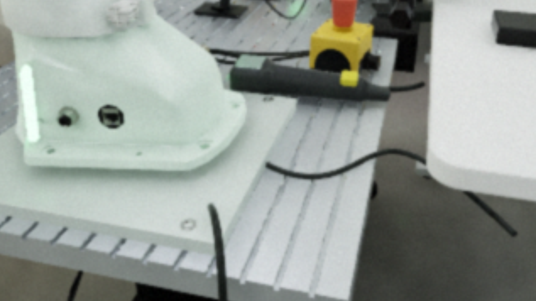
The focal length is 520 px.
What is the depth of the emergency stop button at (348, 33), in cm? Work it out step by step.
Real size ≈ 8.0 cm
Endpoints: (312, 33), (371, 33)
Apparent size = 371 - 312 = 59 px
Depth = focal length · real size / apparent size = 520 · 8.0 / 59 = 70.5 cm
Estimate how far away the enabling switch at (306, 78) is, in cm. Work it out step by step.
Real size ≈ 17.4 cm
Endpoints: (230, 72), (378, 85)
Apparent size = √((378 - 230)² + (85 - 72)²) = 149 px
Depth = focal length · real size / apparent size = 520 · 17.4 / 149 = 60.7 cm
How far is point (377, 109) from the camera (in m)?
0.61
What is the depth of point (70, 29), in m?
0.43
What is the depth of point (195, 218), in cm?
41.1
